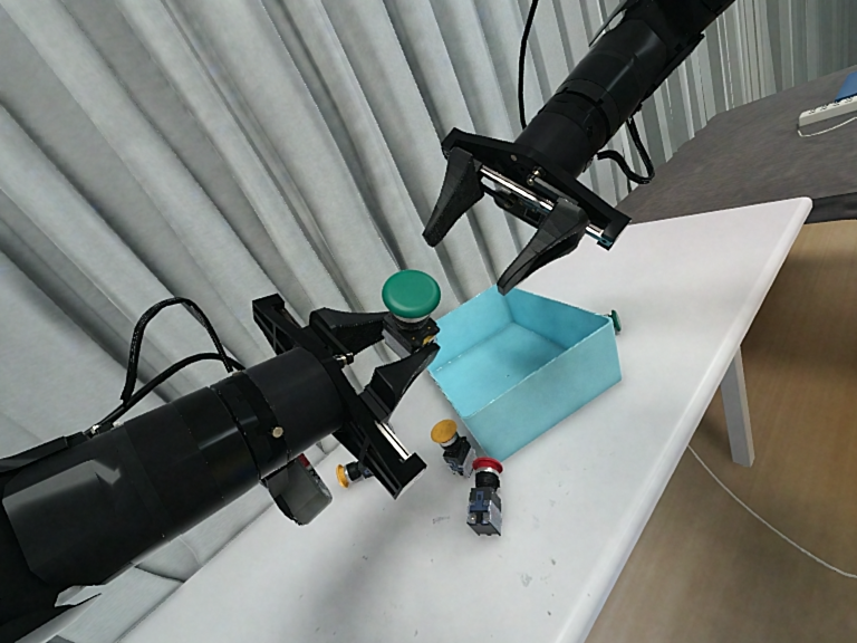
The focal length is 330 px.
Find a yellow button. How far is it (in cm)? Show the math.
Pixel: (455, 454)
Opposite edges: (439, 421), (470, 475)
Apparent size = sqrt((470 - 439)^2 + (475 - 421)^2) = 62 px
Actual size: about 8.4 cm
Distance from the camera = focal length * actual size / apparent size = 330 * 8.4 / 62 = 44.7 cm
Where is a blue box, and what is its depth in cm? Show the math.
Pixel: (559, 351)
Opposite edges: (450, 403), (587, 310)
Apparent size = sqrt((587 - 450)^2 + (403 - 310)^2) = 166 px
Actual size: about 27.5 cm
Distance from the camera = focal length * actual size / apparent size = 330 * 27.5 / 166 = 54.7 cm
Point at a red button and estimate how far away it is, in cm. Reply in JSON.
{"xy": [481, 496], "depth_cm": 37.1}
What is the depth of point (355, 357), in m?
0.619
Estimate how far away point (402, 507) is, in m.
0.455
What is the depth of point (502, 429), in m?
0.421
